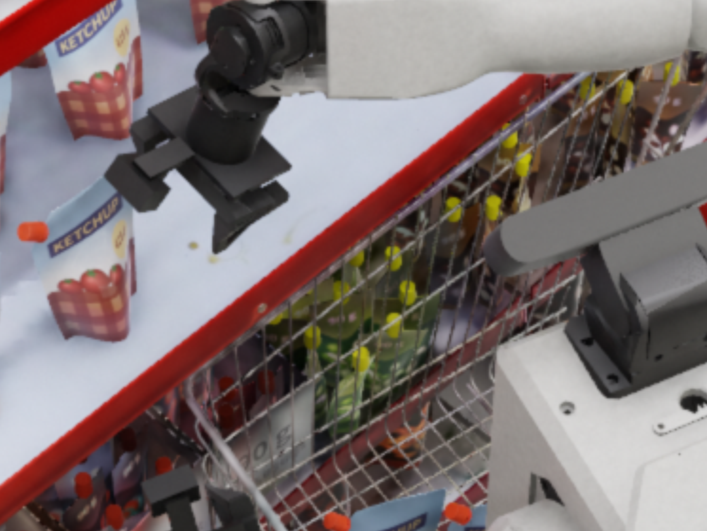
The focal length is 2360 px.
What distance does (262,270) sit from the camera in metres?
2.14

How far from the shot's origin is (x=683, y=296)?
4.629 feet

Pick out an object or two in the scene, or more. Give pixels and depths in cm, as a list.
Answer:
- wire shopping cart (544, 103): 226.6 cm

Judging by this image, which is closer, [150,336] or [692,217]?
[692,217]

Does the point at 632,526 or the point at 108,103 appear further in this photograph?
the point at 108,103

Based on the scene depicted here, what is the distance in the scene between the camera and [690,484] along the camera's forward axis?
1.32 m

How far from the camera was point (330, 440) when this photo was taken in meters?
2.47

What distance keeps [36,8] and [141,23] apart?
1.760 feet

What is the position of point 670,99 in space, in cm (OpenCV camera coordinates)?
(34.9, -18.3, 260.5)

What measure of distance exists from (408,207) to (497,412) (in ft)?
2.35

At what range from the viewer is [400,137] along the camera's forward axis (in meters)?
2.23

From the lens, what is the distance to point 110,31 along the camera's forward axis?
216.3 centimetres

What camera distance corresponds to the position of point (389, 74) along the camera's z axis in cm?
174.8

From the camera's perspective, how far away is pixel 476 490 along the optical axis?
9.183 feet

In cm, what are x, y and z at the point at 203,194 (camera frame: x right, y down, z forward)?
(-11.7, -5.5, 183.8)

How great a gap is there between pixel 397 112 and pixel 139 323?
0.34m

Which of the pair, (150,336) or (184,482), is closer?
(184,482)

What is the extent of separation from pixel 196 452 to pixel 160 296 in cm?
23.8
